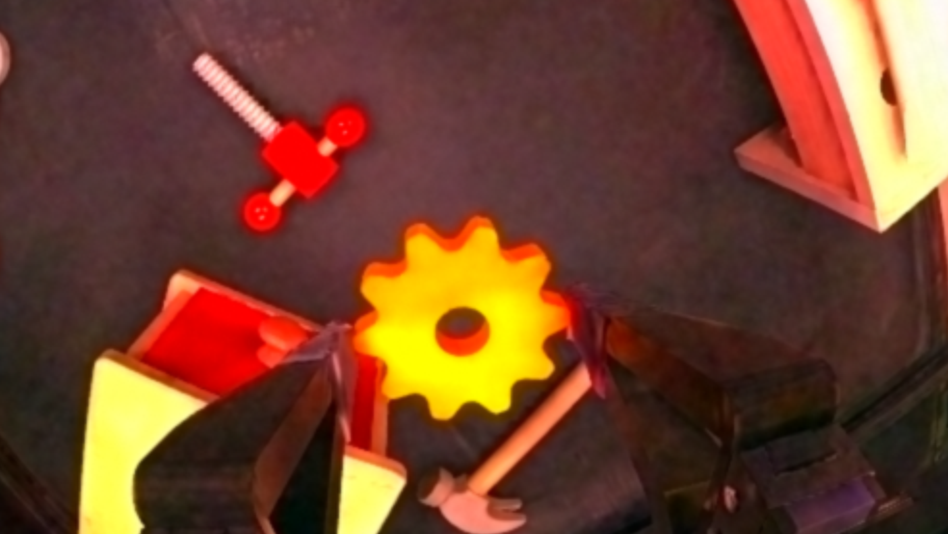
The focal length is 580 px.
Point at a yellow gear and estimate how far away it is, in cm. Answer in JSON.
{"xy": [513, 299], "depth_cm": 13.9}
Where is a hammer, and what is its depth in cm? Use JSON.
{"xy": [471, 494], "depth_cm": 35.6}
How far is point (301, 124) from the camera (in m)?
0.299
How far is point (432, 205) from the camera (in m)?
0.318
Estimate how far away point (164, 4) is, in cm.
27.1
